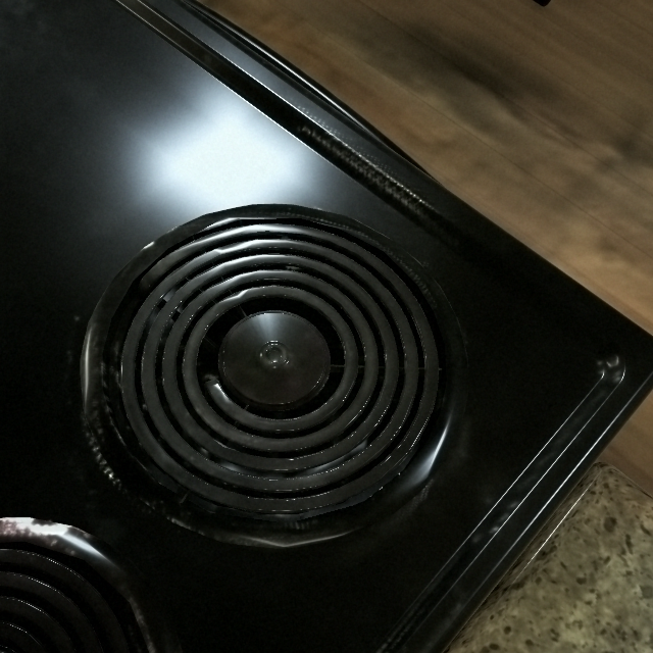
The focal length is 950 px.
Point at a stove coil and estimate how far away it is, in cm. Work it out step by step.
Pixel: (257, 365)
Edges: (120, 368), (438, 368)
Apparent span = 438 - 120 = 318 px
Actual span ≈ 18.4 cm
Distance = focal length × actual span / apparent span = 950 × 18.4 / 318 = 55.0 cm
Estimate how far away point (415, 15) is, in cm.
202.5
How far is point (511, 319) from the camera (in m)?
0.592
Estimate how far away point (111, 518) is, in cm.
51.4
